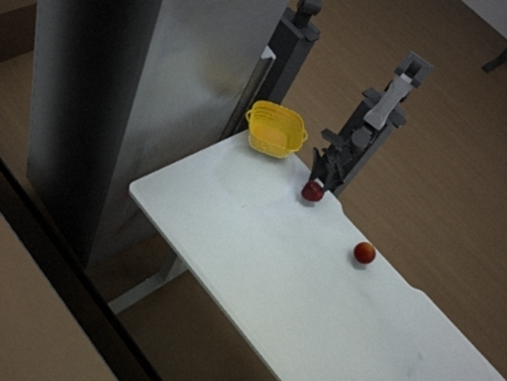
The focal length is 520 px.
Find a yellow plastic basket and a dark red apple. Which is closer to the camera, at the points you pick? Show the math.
Yellow plastic basket: at (263, 130), depth ≈ 187.8 cm
Dark red apple: at (312, 192), depth ≈ 170.4 cm
Compare the depths: 170.4 < 187.8
Closer to the camera: dark red apple
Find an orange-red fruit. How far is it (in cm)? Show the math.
Position in the image: (361, 249)
Opposite edges: (352, 253), (376, 253)
Size in pixels = 376 - 352 = 24 px
True size ≈ 7.2 cm
Distance from the camera = focal length × true size / size in pixels = 520 × 7.2 / 24 = 156.0 cm
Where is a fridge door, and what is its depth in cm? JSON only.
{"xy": [247, 98], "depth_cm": 182.7}
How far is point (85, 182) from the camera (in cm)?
179.7
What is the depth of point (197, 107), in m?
1.63
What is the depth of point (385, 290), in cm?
165.4
